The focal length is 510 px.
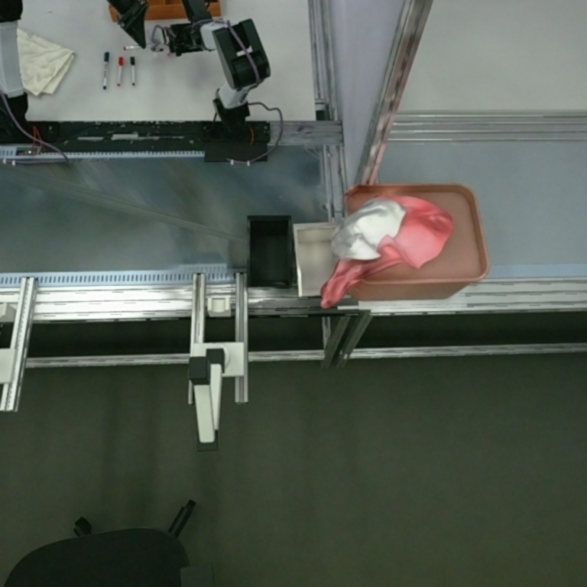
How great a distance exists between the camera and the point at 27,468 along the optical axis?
6.065ft

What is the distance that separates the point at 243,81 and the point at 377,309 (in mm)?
635

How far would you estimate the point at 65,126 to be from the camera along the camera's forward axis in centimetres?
148.0

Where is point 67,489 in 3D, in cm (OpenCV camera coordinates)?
(-81.3, 70.5, 182.8)

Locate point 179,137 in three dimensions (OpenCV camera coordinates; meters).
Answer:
(-0.330, -0.455, 1.478)

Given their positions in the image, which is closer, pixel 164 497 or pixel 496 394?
pixel 164 497

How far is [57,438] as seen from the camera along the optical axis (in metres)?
1.890

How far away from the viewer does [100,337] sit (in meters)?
2.036

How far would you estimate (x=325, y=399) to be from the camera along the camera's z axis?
1.983 meters

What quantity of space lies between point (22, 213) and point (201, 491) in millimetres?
1121

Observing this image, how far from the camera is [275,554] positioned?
1780 mm

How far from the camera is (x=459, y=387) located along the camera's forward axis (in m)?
2.022

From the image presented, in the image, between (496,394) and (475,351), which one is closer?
(475,351)

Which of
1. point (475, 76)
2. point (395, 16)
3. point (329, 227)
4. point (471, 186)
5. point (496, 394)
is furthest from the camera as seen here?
point (496, 394)

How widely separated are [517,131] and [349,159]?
1.828 ft

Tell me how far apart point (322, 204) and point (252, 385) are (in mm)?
871

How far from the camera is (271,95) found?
5.099ft
